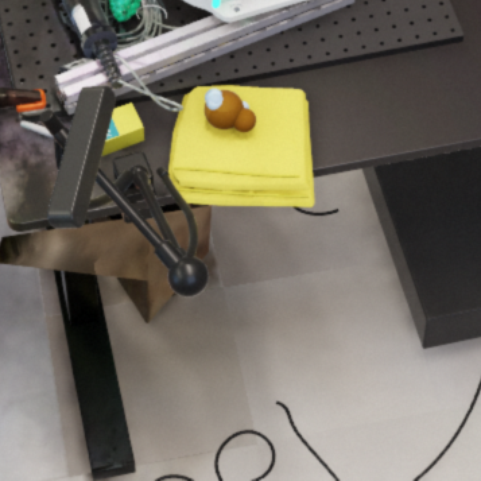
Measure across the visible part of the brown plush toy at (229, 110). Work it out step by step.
True size: about 6.4 cm
Edge pixels: (205, 107), (254, 113)
Size in pixels = sqrt((254 - 205)^2 + (113 - 107)^2) = 49 px
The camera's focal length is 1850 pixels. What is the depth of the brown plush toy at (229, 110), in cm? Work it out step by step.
Depth = focal length * true size / size in pixels = 1850 * 6.4 / 49 = 241.6 cm
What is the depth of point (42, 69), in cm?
246.1
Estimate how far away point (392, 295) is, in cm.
312.5
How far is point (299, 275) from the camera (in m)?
3.145
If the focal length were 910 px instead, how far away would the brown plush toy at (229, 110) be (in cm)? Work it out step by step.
Depth = focal length * true size / size in pixels = 910 * 6.4 / 49 = 118.9 cm
